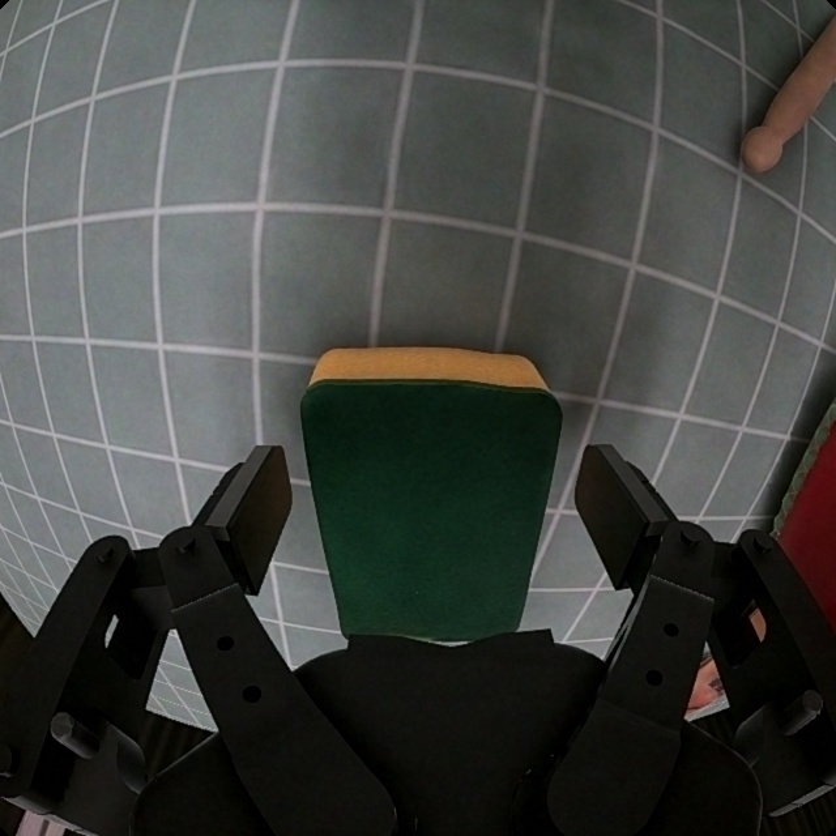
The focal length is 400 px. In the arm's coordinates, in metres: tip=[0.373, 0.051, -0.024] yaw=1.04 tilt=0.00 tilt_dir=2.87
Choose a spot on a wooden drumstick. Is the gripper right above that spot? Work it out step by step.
Wooden drumstick: pixel (754, 144)
Spot straight below the gripper: (433, 434)
Error right in the picture ≈ 0.103 m
Error up in the picture ≈ 0.109 m
Picture right, in the arm's axes = (cos(yaw), sin(yaw)) = (cos(1.04), sin(1.04)) = (0.506, 0.862)
Picture up, in the arm's axes = (-sin(yaw), cos(yaw)) = (-0.862, 0.506)
Move = error right × picture right + error up × picture up = 0.103 × (0.506, 0.862) + 0.109 × (-0.862, 0.506) = (-0.042, 0.144) m
Goal = tip + move = (0.373, 0.051) + (-0.042, 0.144) = (0.331, 0.195) m
Distance to move = √((-0.042)² + 0.144²) = 0.150 m
Lined up (within 0.02 m)? 0.150 ≥ 0.02, so no
